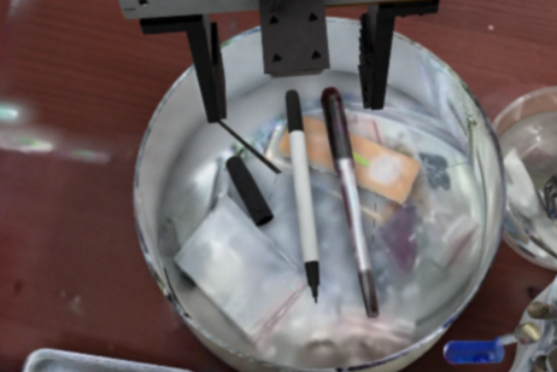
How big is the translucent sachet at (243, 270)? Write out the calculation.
Real size ≈ 7.2 cm
Edges: (198, 226), (282, 309)
Size in the image = √((282 - 198)² + (309 - 226)²) = 118 px
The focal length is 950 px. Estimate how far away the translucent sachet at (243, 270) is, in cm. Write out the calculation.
Depth = focal length · real size / size in the image = 950 · 7.2 / 118 = 58.0 cm
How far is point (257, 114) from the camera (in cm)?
60.9
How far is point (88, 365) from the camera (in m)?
0.564
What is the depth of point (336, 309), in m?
0.550
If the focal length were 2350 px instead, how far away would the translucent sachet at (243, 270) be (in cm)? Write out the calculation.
Depth = focal length · real size / size in the image = 2350 · 7.2 / 118 = 143.4 cm
